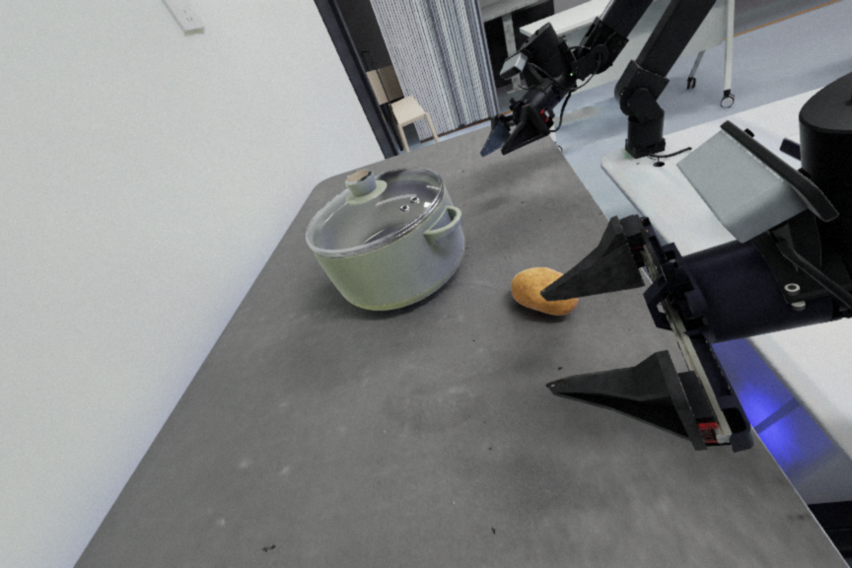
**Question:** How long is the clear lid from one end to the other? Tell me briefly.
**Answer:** 23.4 cm end to end.

